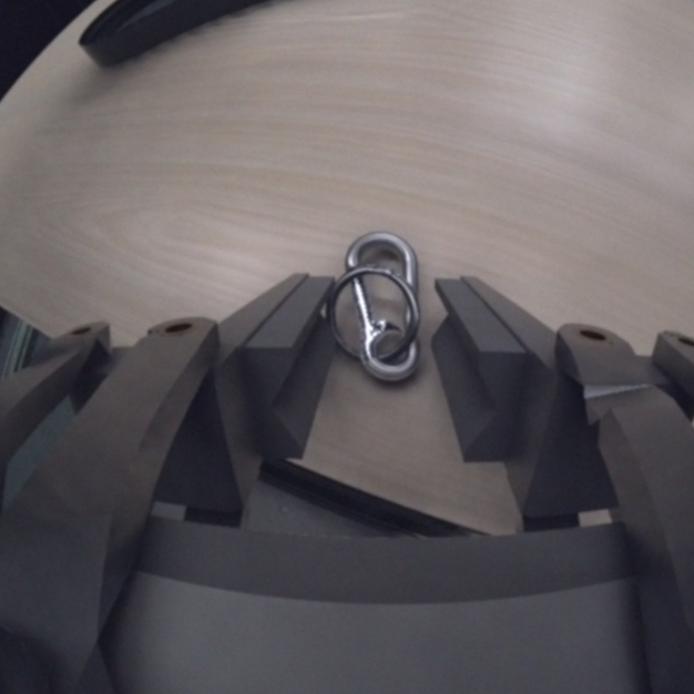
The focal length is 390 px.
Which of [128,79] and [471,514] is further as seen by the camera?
[128,79]

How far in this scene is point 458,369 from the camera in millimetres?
82

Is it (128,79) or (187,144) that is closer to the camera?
(187,144)

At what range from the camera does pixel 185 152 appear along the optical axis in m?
0.163

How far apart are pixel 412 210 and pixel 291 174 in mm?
53

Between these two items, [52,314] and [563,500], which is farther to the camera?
[52,314]

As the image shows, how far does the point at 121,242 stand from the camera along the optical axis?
0.156m

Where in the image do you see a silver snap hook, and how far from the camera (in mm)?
(351, 263), 117 mm

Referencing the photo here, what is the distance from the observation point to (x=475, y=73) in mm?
145

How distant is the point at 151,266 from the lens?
0.483 ft

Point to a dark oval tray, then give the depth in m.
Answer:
(109,44), 0.196 m

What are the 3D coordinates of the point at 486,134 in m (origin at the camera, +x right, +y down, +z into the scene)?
(0.055, -0.088, 0.134)

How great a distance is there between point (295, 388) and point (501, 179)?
11.2cm

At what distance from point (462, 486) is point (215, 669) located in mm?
103

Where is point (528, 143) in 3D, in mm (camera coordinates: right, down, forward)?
(72, -85, 130)

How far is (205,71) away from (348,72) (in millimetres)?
95

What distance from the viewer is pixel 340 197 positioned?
5.40 inches

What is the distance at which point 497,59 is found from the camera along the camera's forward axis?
14.7cm

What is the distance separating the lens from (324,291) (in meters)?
0.092
